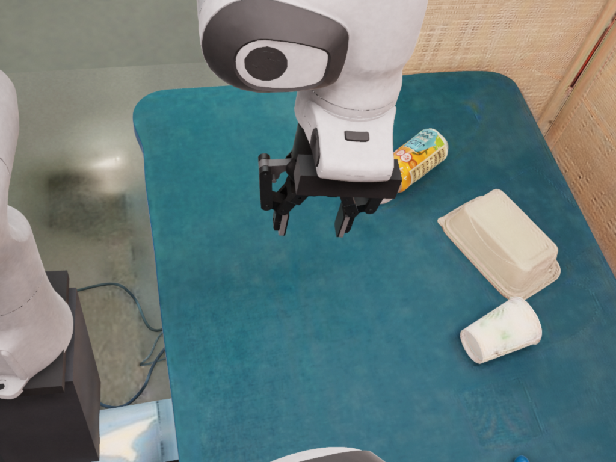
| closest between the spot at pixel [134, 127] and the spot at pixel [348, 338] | The spot at pixel [348, 338]. |
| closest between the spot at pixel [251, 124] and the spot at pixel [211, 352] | The spot at pixel [211, 352]. |
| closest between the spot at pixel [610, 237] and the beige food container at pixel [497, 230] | The beige food container at pixel [497, 230]. |
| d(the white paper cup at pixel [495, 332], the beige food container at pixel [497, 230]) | 17.7 cm. |
